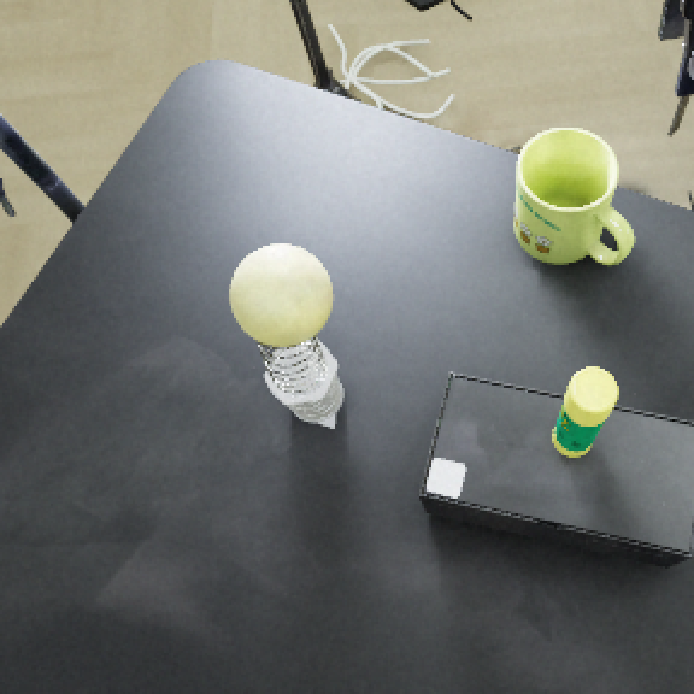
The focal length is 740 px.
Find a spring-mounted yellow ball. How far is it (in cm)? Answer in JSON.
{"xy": [283, 290], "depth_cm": 50.0}
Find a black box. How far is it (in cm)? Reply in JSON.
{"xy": [663, 456], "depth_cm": 55.2}
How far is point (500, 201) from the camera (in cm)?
73.1
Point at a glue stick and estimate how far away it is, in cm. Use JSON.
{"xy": [579, 444], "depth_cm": 52.1}
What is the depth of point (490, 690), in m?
0.567
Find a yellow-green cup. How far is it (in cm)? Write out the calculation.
Position in the image: (586, 177)
Edges: (573, 128), (573, 262)
Size in the image = 262 - 128 = 134 px
Actual size ≈ 12.0 cm
Distance = focal length * actual size / size in the image = 740 * 12.0 / 134 = 66.3 cm
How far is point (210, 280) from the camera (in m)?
0.714
